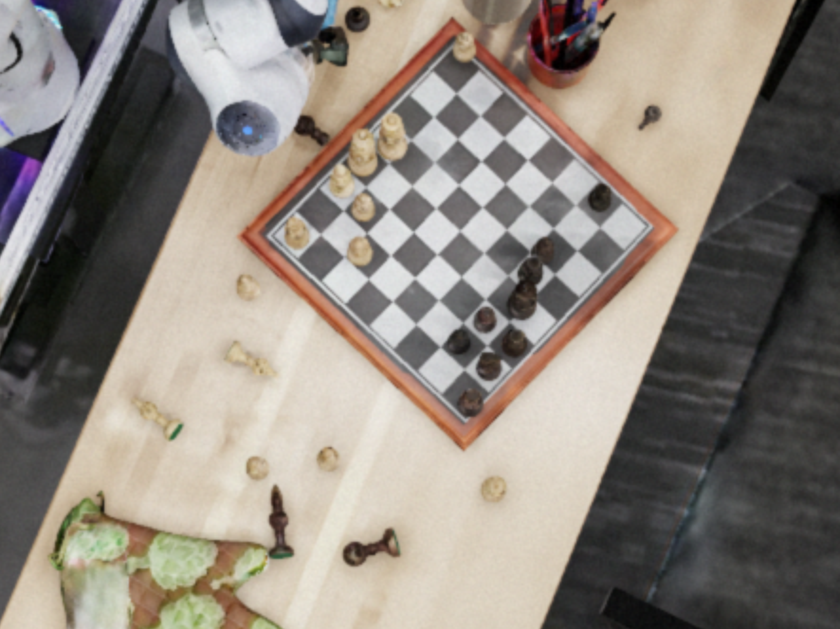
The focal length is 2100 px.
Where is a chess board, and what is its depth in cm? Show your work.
Position in the image: (512, 150)
Opposite edges: (346, 125), (570, 342)
Apparent size = √((570 − 346)² + (342 − 125)²) = 312 px
True size ≈ 37.7 cm
Distance from the camera = focal length × true size / apparent size = 2100 × 37.7 / 312 = 253.8 cm
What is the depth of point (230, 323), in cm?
252.7
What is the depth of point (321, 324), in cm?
253.0
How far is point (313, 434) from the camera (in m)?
2.518
